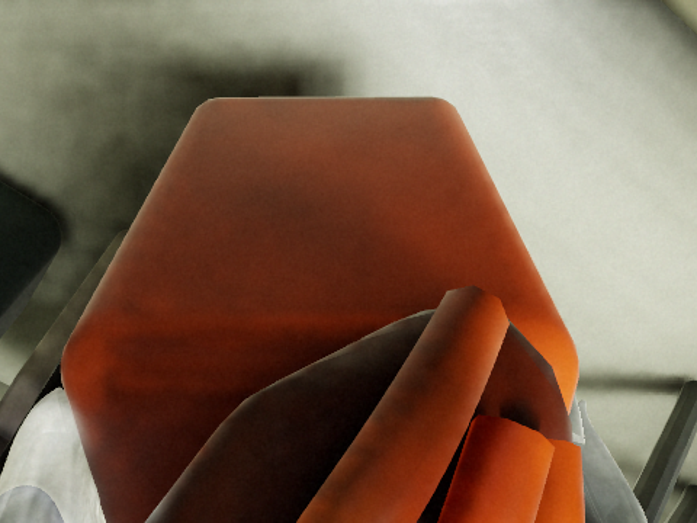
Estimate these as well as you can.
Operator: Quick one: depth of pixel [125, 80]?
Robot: Depth: 23.9cm.
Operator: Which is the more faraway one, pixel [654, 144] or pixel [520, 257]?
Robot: Pixel [654, 144] is deeper.
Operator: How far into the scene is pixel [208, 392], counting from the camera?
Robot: That's 8.1cm.
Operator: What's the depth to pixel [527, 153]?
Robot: Roughly 24.7cm.
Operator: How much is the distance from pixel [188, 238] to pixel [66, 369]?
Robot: Somewhere around 2.8cm.
